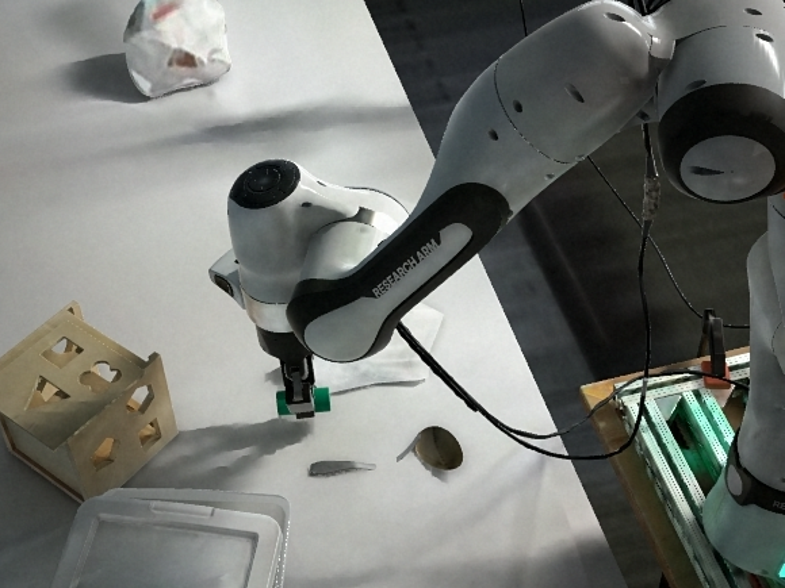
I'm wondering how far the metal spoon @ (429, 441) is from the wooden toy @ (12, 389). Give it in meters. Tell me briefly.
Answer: roughly 0.47 m
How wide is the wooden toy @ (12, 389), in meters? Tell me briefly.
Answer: About 0.13 m across.
